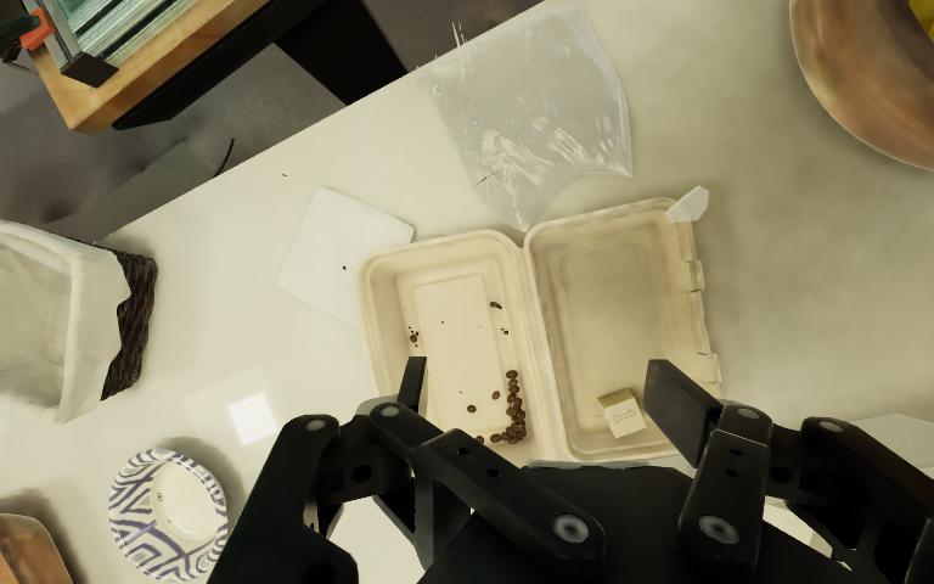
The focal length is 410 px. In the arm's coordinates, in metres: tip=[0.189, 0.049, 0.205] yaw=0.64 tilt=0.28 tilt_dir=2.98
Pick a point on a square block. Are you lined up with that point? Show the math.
Square block: at (622, 413)
Spot straight below the gripper: (532, 316)
Gap right in the image ≈ 0.082 m
Gap up in the image ≈ -0.086 m
Image right, in the arm's axes = (cos(yaw), sin(yaw)) = (cos(0.64), sin(0.64)) = (0.802, 0.597)
Image up, in the arm's axes = (-sin(yaw), cos(yaw)) = (-0.597, 0.802)
Move = gap right × image right + gap up × image up = 0.082 × (0.802, 0.597) + (-0.086) × (-0.597, 0.802) = (0.117, -0.020) m
Goal = tip + move = (0.189, 0.049) + (0.117, -0.020) = (0.306, 0.029) m
Length of the move = √(0.117² + (-0.020)²) = 0.119 m
Lined up (within 0.02 m)? 0.119 ≥ 0.02, so no
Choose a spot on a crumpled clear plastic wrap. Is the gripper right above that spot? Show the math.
Crumpled clear plastic wrap: at (563, 122)
Spot straight below the gripper: (532, 316)
Gap right in the image ≈ 0.022 m
Gap up in the image ≈ 0.175 m
Image right, in the arm's axes = (cos(yaw), sin(yaw)) = (cos(0.64), sin(0.64)) = (0.802, 0.597)
Image up, in the arm's axes = (-sin(yaw), cos(yaw)) = (-0.597, 0.802)
Move = gap right × image right + gap up × image up = 0.022 × (0.802, 0.597) + 0.175 × (-0.597, 0.802) = (-0.087, 0.153) m
Goal = tip + move = (0.189, 0.049) + (-0.087, 0.153) = (0.102, 0.202) m
Length of the move = √((-0.087)² + 0.153²) = 0.176 m
Lined up (within 0.02 m)? 0.176 ≥ 0.02, so no
